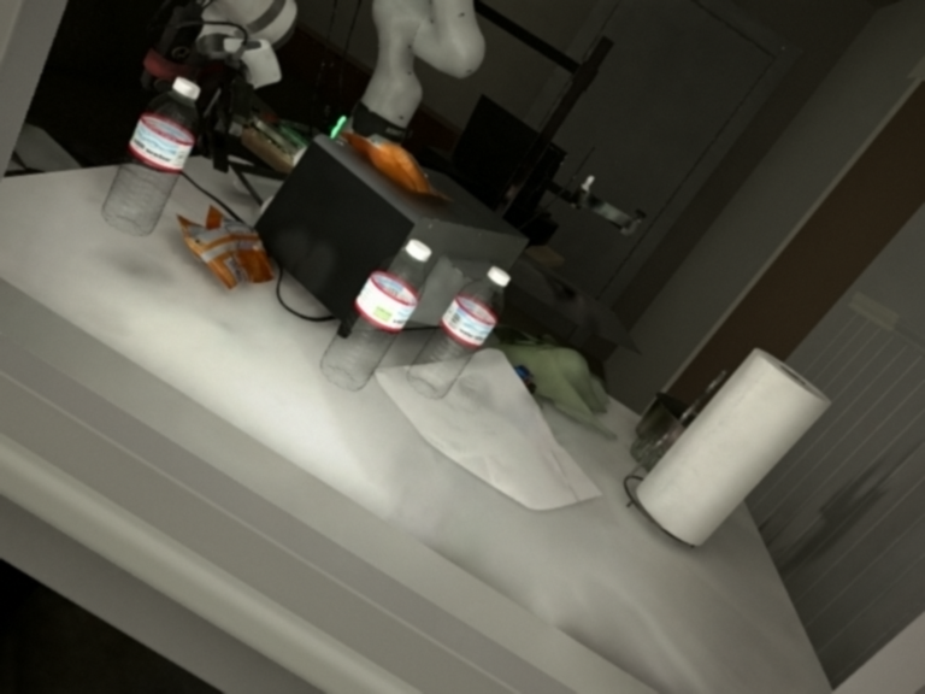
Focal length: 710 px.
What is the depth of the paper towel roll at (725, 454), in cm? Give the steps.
True size: about 28.4 cm
Edge pixels: (664, 527), (796, 372)
Apparent size = sqrt((796 - 664)^2 + (527 - 372)^2) = 204 px
Distance from the camera = focal length * true size / apparent size = 710 * 28.4 / 204 = 98.8 cm
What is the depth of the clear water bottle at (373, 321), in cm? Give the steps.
True size: about 18.0 cm
Edge pixels: (334, 384), (415, 256)
Apparent size = sqrt((415 - 334)^2 + (384 - 256)^2) = 151 px
Distance from the camera = focal length * true size / apparent size = 710 * 18.0 / 151 = 84.6 cm
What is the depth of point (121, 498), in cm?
47.2
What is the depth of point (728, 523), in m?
1.213
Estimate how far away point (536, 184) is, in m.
1.738
